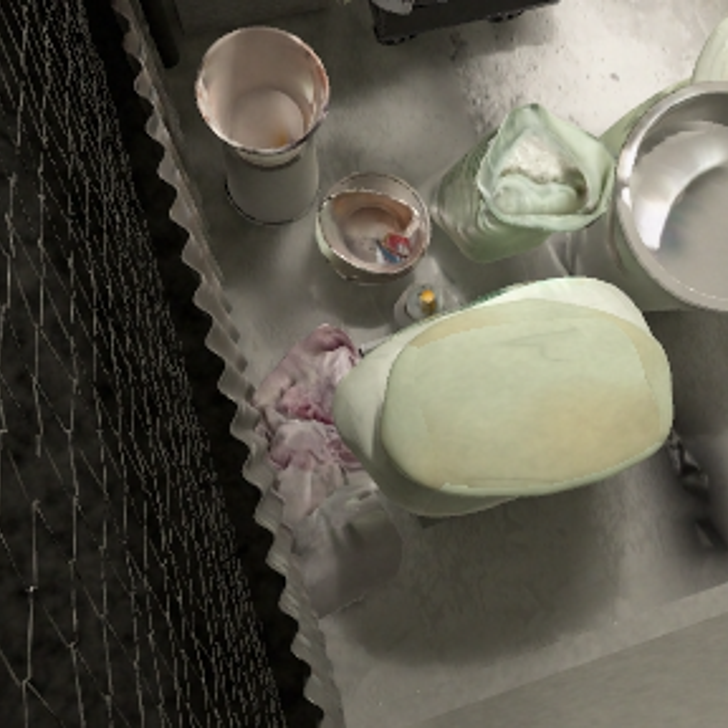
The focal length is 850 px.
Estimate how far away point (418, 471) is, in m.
1.65
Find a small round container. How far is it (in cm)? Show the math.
Location: (360, 228)
Edges: (324, 205), (419, 253)
Size in the image = √((419 - 324)² + (253 - 205)²) = 106 px
Physical size ≈ 26.8 cm
Distance from the camera = focal length × physical size / size in the image = 850 × 26.8 / 106 = 214.9 cm
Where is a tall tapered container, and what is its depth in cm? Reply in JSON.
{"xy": [269, 122], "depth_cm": 197.0}
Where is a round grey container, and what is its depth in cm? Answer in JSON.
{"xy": [724, 216], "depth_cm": 205.2}
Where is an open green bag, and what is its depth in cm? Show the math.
Location: (524, 206)
Edges: (461, 249), (588, 133)
Size in the image = √((588 - 461)² + (249 - 133)²) = 172 px
Physical size ≈ 43.9 cm
Distance from the camera = focal length × physical size / size in the image = 850 × 43.9 / 172 = 216.9 cm
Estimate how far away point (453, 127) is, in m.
2.50
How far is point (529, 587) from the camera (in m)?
2.43
